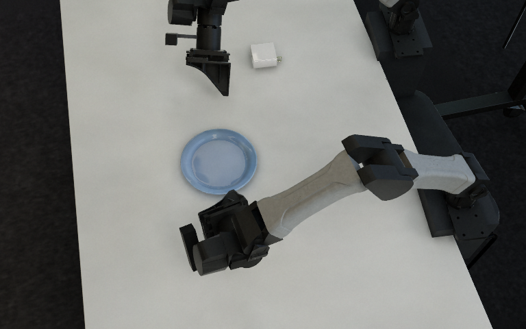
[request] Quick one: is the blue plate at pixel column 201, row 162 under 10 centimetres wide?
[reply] no
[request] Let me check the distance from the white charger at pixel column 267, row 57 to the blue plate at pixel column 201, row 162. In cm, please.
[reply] 33
